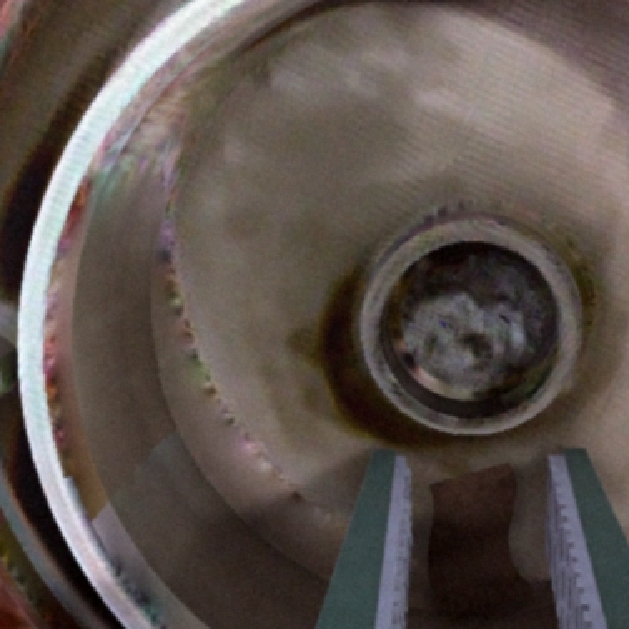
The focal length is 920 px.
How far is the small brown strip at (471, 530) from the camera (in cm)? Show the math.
True span: about 2.9 cm
Edge pixels: (463, 476), (484, 607)
Span in pixels = sqrt((484 - 463)^2 + (607 - 476)^2) = 133 px
Depth = focal length * true span / span in pixels = 920 * 2.9 / 133 = 20.1 cm
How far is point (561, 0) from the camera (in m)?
0.173
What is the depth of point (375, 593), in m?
0.142
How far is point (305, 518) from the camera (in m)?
0.195
